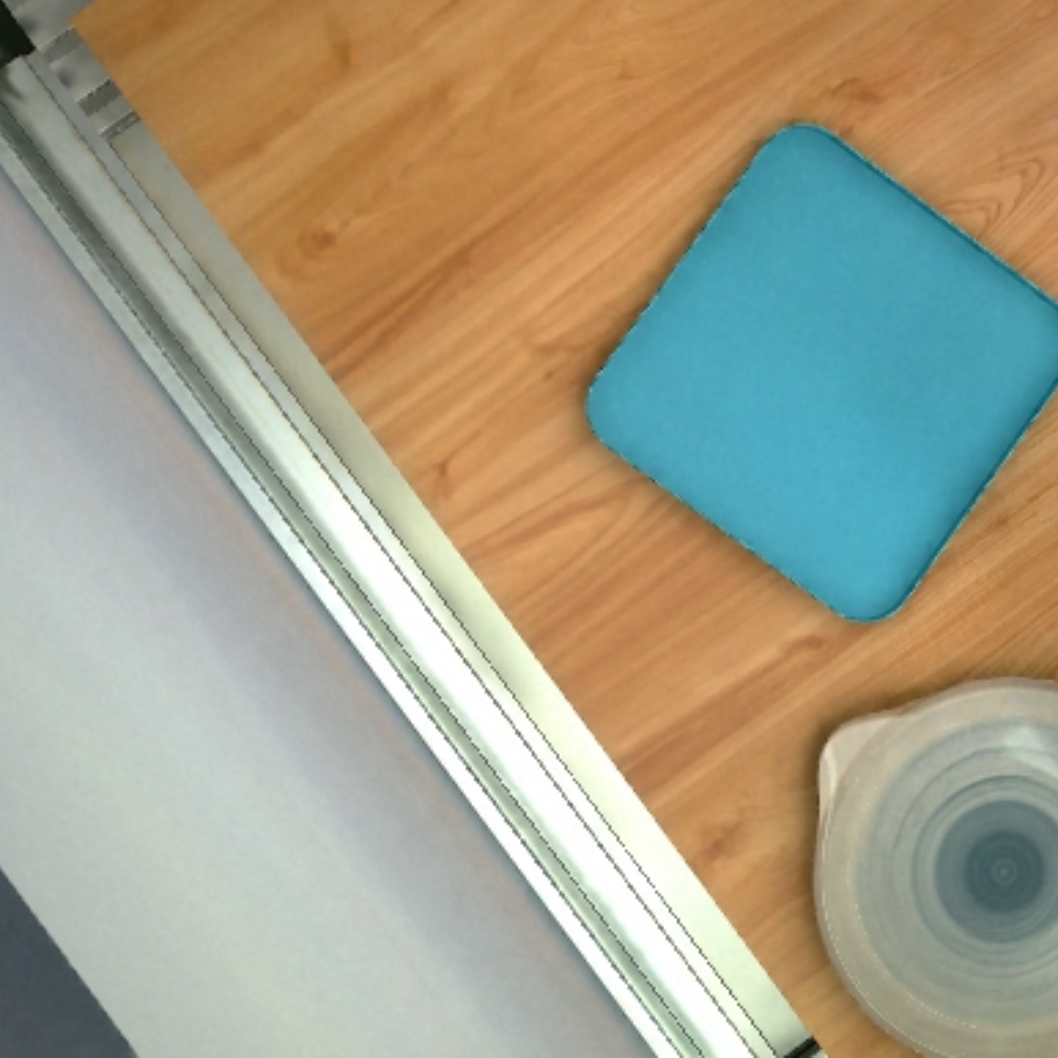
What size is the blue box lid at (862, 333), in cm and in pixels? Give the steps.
True size ≈ 18.8 cm
Opposite edges: (720, 530), (945, 219)
Apparent size = √((945 − 720)² + (530 − 219)²) = 384 px
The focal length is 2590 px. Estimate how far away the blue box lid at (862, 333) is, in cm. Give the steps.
Distance = focal length × true size ÷ apparent size = 2590 × 18.8 ÷ 384 = 126.8 cm
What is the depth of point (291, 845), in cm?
58.6
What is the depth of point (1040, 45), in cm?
127.9
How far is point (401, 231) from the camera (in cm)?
123.6
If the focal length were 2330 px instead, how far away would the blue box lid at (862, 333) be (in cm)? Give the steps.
Distance = focal length × true size ÷ apparent size = 2330 × 18.8 ÷ 384 = 114.1 cm
